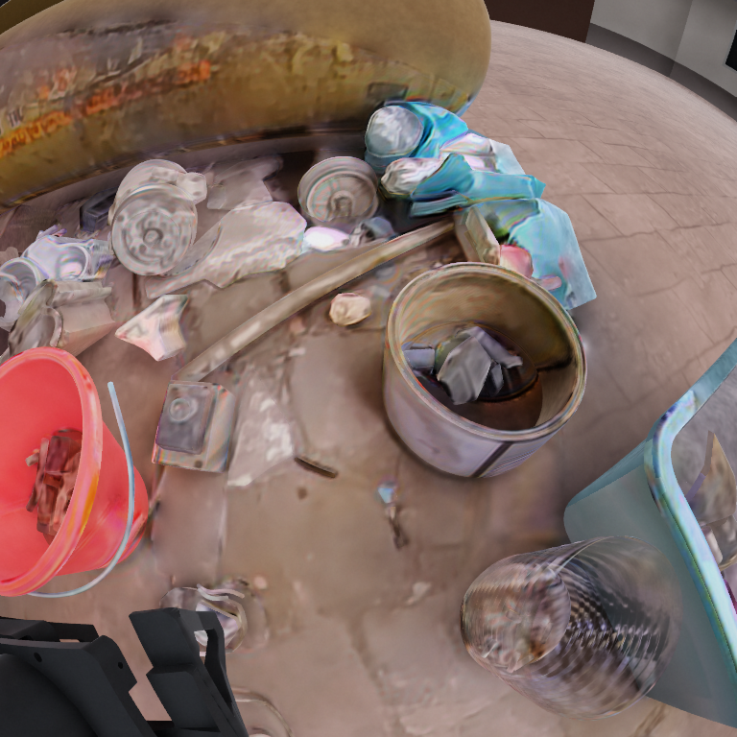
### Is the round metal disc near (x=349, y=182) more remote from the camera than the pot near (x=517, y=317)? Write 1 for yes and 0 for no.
1

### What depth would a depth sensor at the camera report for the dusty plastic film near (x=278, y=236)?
17.0 inches.

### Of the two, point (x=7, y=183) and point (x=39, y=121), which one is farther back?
Point (x=7, y=183).

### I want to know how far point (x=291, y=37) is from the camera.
10.4 inches.

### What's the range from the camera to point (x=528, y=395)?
11.8 inches.

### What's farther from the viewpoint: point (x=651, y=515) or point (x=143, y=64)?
Point (x=143, y=64).

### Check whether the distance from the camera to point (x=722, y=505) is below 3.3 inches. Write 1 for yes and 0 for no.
0

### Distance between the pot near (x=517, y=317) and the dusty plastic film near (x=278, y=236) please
11.7 inches.

